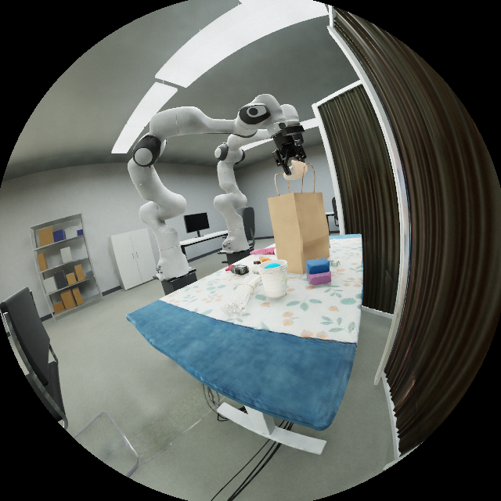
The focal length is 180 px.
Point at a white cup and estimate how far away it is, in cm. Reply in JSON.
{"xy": [275, 287], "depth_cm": 42.2}
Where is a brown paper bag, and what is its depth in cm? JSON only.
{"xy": [300, 214], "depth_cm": 54.3}
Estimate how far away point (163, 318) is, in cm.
41.0
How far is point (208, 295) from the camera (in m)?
0.527
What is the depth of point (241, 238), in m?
1.158
